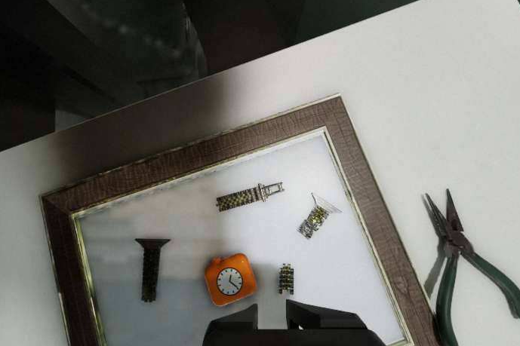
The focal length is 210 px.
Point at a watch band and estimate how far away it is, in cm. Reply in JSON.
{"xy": [317, 218], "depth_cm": 19.6}
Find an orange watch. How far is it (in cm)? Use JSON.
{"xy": [223, 274], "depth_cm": 18.2}
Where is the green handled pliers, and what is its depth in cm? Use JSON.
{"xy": [517, 299], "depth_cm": 18.6}
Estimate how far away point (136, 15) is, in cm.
57.9
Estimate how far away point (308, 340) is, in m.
0.082
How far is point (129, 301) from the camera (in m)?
0.193
